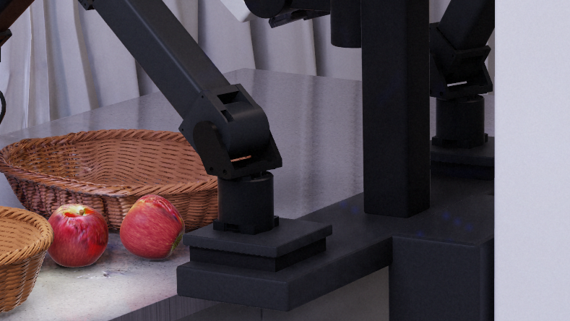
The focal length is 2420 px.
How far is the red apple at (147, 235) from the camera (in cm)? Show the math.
Real size: about 7.5 cm
Endpoints: (135, 255), (170, 202)
Apparent size = sqrt((170 - 135)^2 + (255 - 202)^2) = 64 px
Depth = focal length * real size / apparent size = 2420 * 7.5 / 64 = 283.6 cm
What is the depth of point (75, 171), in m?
3.23
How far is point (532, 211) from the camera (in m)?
2.64
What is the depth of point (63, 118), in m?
3.68
